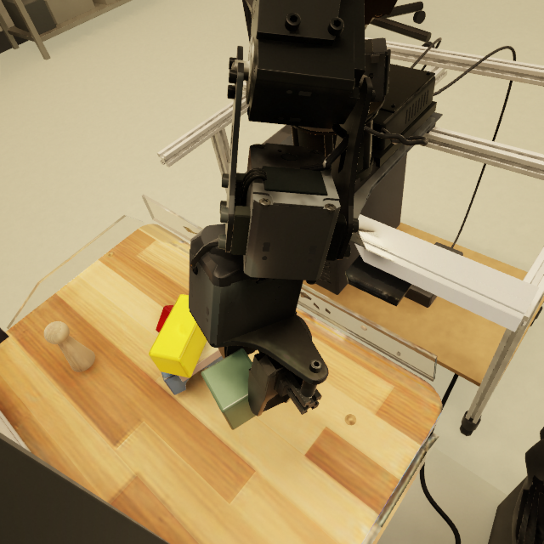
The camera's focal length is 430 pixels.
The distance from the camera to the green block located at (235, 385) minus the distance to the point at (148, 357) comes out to -165 millimetres.
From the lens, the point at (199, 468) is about 336 millimetres away.
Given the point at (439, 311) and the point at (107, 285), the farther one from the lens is the point at (439, 311).
